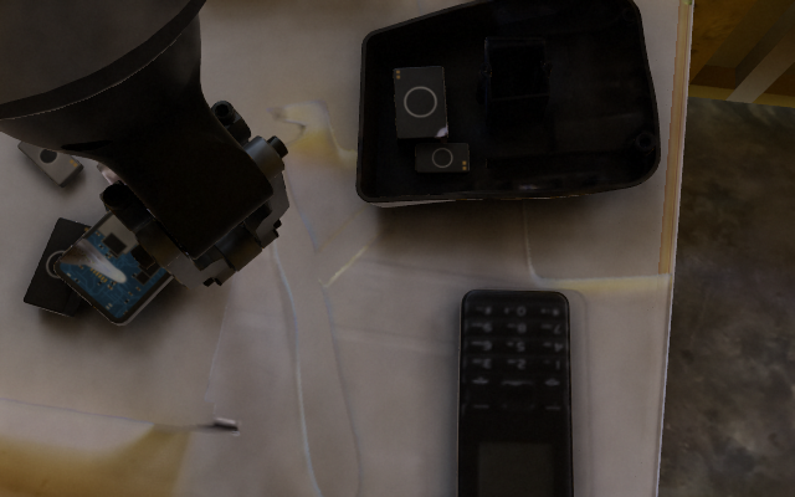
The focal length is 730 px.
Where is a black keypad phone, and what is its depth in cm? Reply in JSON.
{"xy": [503, 411], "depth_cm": 31.0}
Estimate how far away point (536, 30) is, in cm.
36.3
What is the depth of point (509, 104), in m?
0.329
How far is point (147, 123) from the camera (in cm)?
14.1
